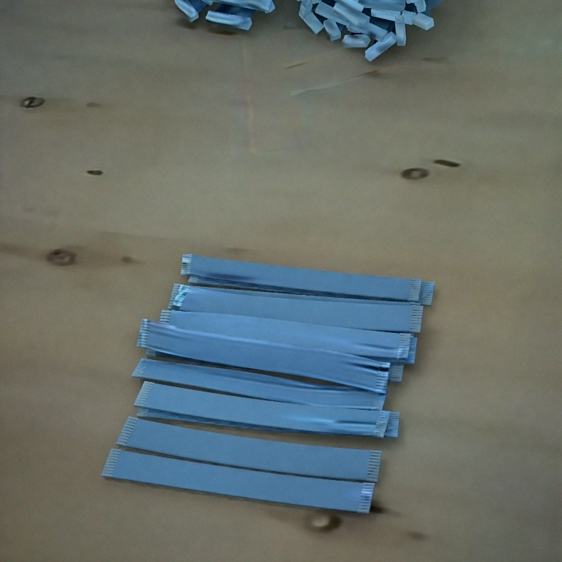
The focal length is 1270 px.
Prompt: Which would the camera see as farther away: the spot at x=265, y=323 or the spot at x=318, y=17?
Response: the spot at x=318, y=17

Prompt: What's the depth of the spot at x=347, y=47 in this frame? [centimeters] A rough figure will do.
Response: 55 centimeters

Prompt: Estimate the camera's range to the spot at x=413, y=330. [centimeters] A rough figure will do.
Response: 42 centimeters

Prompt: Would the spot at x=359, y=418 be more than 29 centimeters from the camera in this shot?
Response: yes

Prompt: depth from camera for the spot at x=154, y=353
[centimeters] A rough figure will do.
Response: 44 centimeters

